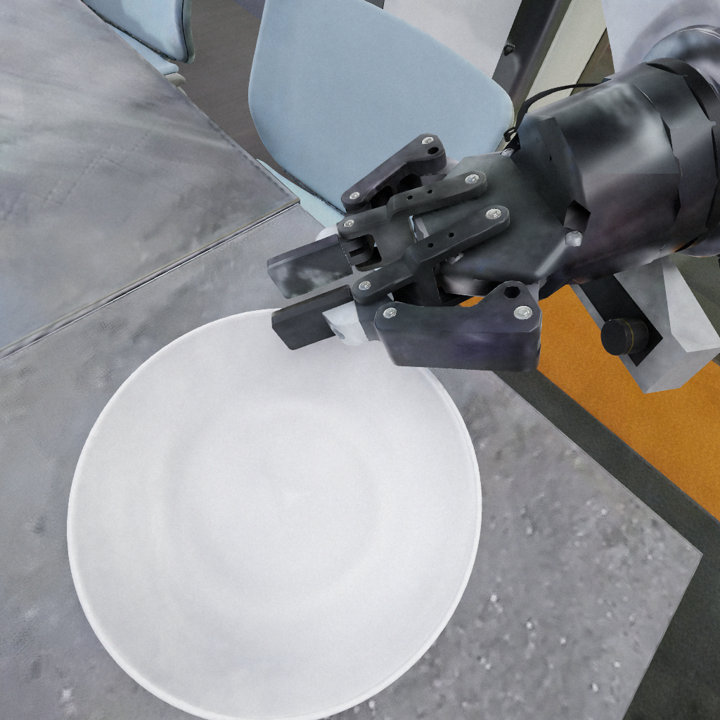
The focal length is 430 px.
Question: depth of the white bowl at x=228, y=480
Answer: 0.236 metres

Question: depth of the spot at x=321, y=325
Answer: 0.189 metres

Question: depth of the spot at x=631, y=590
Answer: 0.246 metres

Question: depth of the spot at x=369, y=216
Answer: 0.197 metres

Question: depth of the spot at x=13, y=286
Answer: 0.285 metres

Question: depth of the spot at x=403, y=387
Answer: 0.238 metres

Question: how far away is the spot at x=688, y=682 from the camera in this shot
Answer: 1.097 metres

